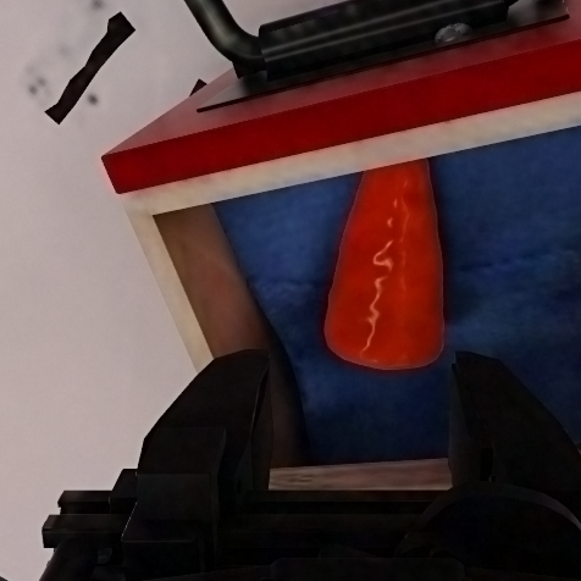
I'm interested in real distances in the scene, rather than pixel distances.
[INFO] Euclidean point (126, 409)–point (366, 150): 23.7 cm
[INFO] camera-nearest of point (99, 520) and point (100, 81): point (99, 520)
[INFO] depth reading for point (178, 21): 24.3 cm
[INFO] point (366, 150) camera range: 15.0 cm
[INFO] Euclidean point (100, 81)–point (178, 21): 3.8 cm
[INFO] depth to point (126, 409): 35.5 cm
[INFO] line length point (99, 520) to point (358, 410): 11.1 cm
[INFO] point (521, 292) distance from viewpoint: 20.9 cm
